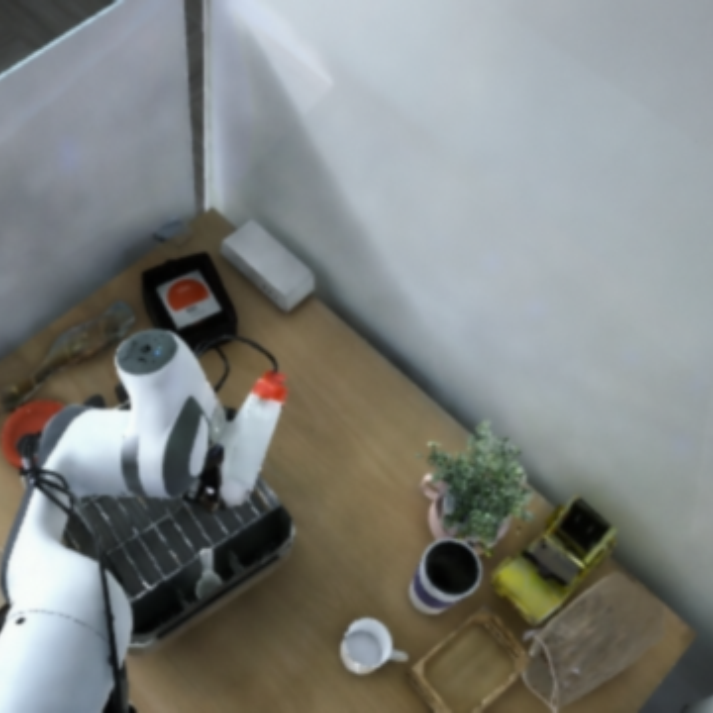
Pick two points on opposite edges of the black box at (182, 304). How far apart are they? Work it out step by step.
Physical size: about 15.0 cm
Edges: (148, 317), (225, 289)
Apparent size = sqrt((225 - 148)^2 + (317 - 289)^2) = 82 px
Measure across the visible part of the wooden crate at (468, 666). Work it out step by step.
Physical size: about 16.7 cm
Edges: (429, 704), (510, 633)
Apparent size = sqrt((510 - 429)^2 + (704 - 633)^2) = 108 px
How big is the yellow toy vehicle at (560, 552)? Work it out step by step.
Physical size: about 20.1 cm
Edges: (511, 605), (597, 513)
Apparent size = sqrt((597 - 511)^2 + (605 - 513)^2) = 126 px
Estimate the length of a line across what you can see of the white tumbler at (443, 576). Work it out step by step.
Physical size: about 8.3 cm
Edges: (423, 556), (464, 598)
Apparent size = sqrt((464 - 423)^2 + (598 - 556)^2) = 59 px
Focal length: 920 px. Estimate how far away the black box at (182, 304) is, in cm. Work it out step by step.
Depth = focal length * physical size / apparent size = 920 * 15.0 / 82 = 168.3 cm
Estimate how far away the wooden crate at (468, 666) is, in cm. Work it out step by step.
Depth = focal length * physical size / apparent size = 920 * 16.7 / 108 = 142.3 cm
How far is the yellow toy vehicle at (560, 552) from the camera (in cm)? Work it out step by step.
Depth = focal length * physical size / apparent size = 920 * 20.1 / 126 = 146.8 cm
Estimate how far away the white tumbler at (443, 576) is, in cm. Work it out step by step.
Depth = focal length * physical size / apparent size = 920 * 8.3 / 59 = 129.4 cm
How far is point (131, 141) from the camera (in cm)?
158.7
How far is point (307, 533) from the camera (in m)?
1.545
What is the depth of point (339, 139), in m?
1.442
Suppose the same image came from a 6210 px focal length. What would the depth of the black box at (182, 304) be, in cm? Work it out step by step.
Depth = focal length * physical size / apparent size = 6210 * 15.0 / 82 = 1136.0 cm
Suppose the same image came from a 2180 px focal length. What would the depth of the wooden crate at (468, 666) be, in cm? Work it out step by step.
Depth = focal length * physical size / apparent size = 2180 * 16.7 / 108 = 337.1 cm
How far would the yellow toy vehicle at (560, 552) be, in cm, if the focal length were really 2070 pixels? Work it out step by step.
Depth = focal length * physical size / apparent size = 2070 * 20.1 / 126 = 330.2 cm
